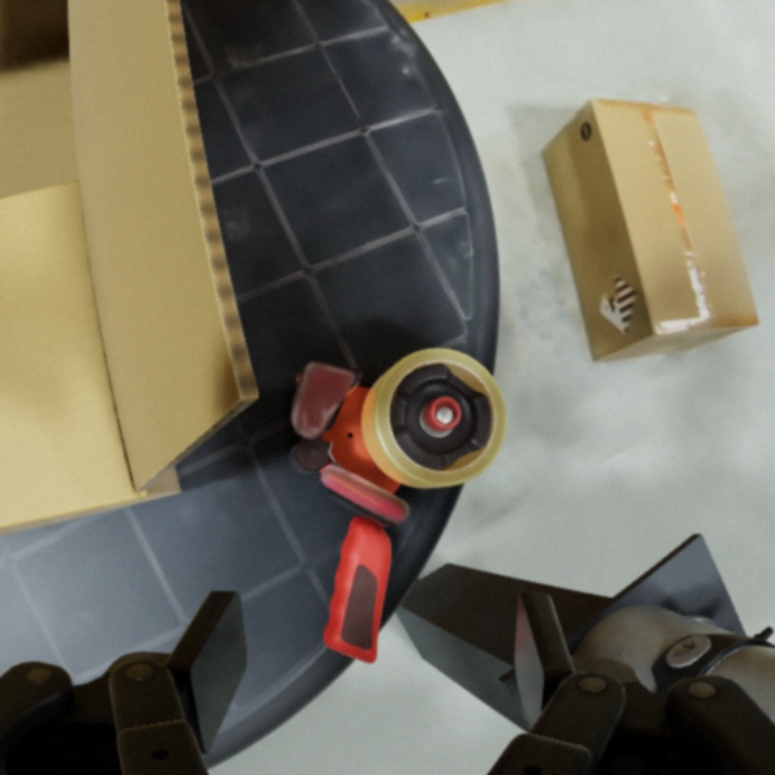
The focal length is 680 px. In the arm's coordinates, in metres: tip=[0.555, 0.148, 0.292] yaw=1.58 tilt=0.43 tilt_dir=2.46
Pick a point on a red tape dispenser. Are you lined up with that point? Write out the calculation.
Red tape dispenser: pixel (367, 561)
Going straight down, the gripper lands at: (280, 542)
Gap right in the picture ≈ 0.057 m
Gap up in the picture ≈ -0.011 m
Picture right, in the arm's axes = (cos(yaw), sin(yaw)) = (cos(1.58), sin(1.58)) = (-0.009, 1.000)
Picture up, in the arm's axes = (-sin(yaw), cos(yaw)) = (-1.000, -0.009)
Move = gap right × picture right + gap up × picture up = 0.057 × (-0.009, 1.000) + (-0.011) × (-1.000, -0.009) = (0.010, 0.057) m
New position = tip + move = (0.555, 0.148) + (0.010, 0.057) = (0.565, 0.205) m
Distance to move = √(0.010² + 0.057²) = 0.058 m
Lined up (within 0.02 m)? 0.058 ≥ 0.02, so no
